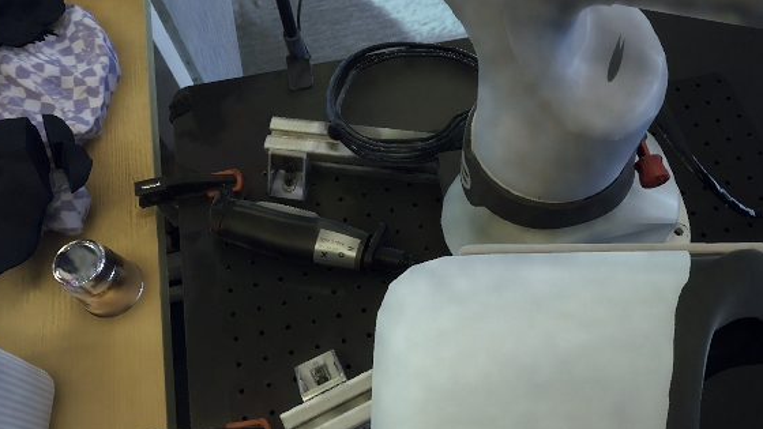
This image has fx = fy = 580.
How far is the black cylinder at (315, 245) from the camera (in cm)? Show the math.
Physical span ≈ 4.7 cm
Opposite edges: (311, 264), (322, 218)
Span in the image = √((322 − 311)² + (264 − 218)²) = 47 px
Distance from the camera = focal length × physical span ÷ span in the image = 580 × 4.7 ÷ 47 = 58.0 cm
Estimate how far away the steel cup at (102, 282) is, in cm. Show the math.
Physical span ≈ 8.7 cm
Opposite edges: (56, 255), (136, 302)
Span in the image = √((136 − 56)² + (302 − 255)²) = 93 px
Distance from the camera = focal length × physical span ÷ span in the image = 580 × 8.7 ÷ 93 = 54.3 cm
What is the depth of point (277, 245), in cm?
56.6
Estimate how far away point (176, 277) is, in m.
1.078
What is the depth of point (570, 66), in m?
0.295
